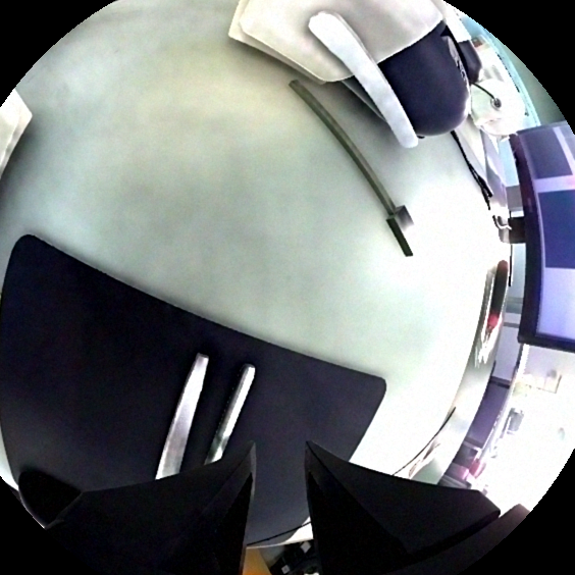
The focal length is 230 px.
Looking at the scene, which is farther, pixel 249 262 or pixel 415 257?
pixel 415 257

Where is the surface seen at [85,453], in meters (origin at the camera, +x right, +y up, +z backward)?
(-0.126, -0.104, -0.076)

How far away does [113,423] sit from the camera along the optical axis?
0.088 metres

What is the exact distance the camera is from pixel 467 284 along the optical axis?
23.9 cm

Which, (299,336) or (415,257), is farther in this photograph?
(415,257)

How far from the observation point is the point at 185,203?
0.349 ft

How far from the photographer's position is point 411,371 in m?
0.190

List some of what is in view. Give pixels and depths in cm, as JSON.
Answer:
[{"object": "brush", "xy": [399, 220], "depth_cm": 15.8}, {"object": "metal tweezers", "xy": [186, 416], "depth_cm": 10.0}]

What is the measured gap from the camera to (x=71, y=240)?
8.1cm

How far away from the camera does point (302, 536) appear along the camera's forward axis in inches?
6.06

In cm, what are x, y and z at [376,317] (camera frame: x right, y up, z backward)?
(6.7, -2.2, -16.3)

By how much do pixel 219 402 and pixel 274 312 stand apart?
61 millimetres

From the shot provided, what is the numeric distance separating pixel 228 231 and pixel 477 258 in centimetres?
34.1

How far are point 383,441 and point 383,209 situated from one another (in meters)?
0.220

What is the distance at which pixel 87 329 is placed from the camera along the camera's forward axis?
3.31 inches

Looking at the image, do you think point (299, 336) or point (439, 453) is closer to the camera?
point (299, 336)

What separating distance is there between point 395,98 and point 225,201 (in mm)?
130

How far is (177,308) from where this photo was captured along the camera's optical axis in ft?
0.344
